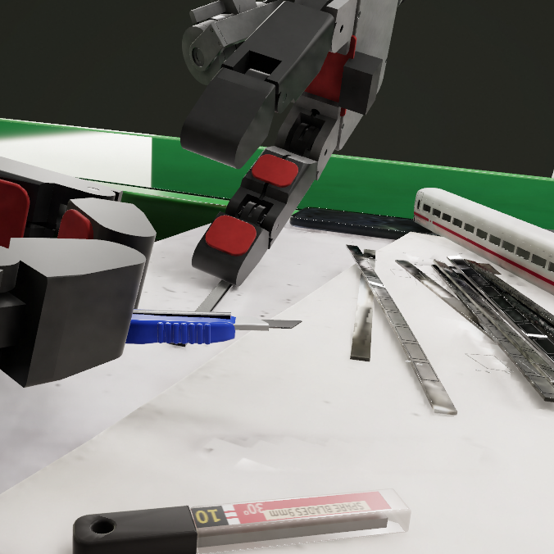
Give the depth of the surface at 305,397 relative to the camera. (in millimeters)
318 millimeters.

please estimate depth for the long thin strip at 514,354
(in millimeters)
Maybe 376 millimeters.

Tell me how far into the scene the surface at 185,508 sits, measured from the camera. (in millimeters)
Approximately 215 millimeters.

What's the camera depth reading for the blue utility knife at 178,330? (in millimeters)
The camera is 276 millimeters from the blue utility knife at 178,330.

